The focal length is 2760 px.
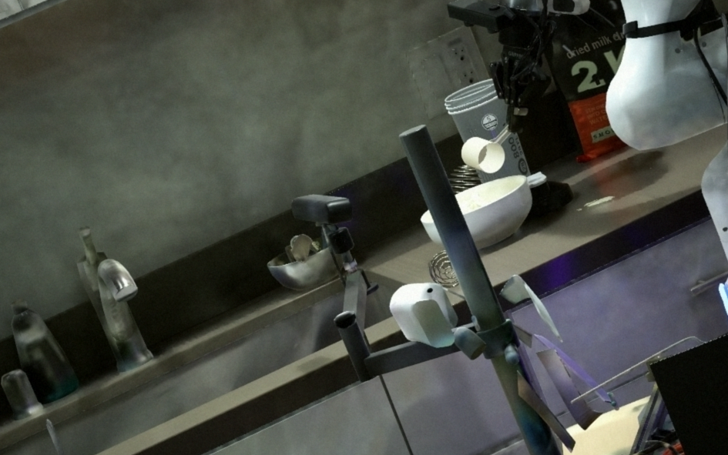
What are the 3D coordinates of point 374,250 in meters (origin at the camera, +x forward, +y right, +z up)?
(4.297, 0.016, -0.036)

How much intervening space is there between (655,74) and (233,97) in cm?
108.4

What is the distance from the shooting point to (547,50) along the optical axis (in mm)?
4344

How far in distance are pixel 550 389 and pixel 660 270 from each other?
22.6 cm

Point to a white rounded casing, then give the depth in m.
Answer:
[434, 325], 3.214 m

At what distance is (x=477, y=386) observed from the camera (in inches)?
148.18

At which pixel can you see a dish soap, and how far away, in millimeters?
(36, 342), 4140 millimeters

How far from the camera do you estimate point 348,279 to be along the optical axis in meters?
3.61

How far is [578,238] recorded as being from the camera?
150.46 inches

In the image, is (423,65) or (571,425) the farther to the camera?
(423,65)

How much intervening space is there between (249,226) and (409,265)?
13.44 inches

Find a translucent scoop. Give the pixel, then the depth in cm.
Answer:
(476,147), 401.1 cm

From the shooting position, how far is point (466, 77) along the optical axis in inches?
172.50

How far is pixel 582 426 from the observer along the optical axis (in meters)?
3.24

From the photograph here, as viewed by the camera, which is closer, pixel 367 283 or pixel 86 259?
pixel 367 283

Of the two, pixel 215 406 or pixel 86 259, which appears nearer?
pixel 215 406

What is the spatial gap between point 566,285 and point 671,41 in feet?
1.76

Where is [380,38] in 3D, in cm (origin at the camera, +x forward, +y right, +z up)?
(434.7, 2.5, 29.7)

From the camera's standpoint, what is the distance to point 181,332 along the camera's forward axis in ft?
14.03

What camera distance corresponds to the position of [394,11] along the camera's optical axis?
4.35 m
